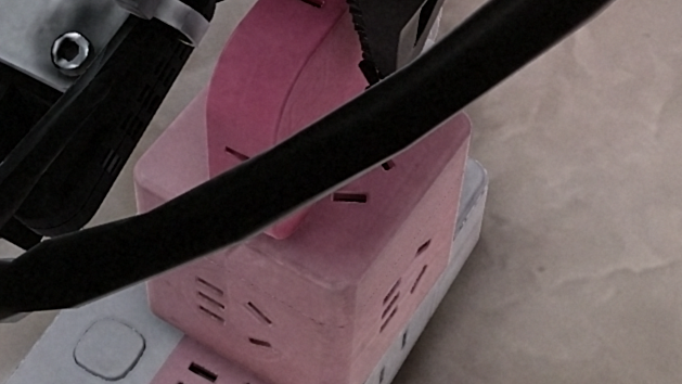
Q1. What's the range from the camera to the spot at (136, 380)? (in centimetres)
A1. 39.4

Q2. Estimate, in the real 3D scene, the distance from the spot at (342, 257) to the spot at (381, 256). (in centimetres)
A2. 1.0

Q3. Tell me how far it is between the spot at (136, 380) and the spot at (463, 317). (in centimetres)
A3. 10.0

Q4. Less than 30 centimetres between the lens and the spot at (516, 215)?
A4. Nope

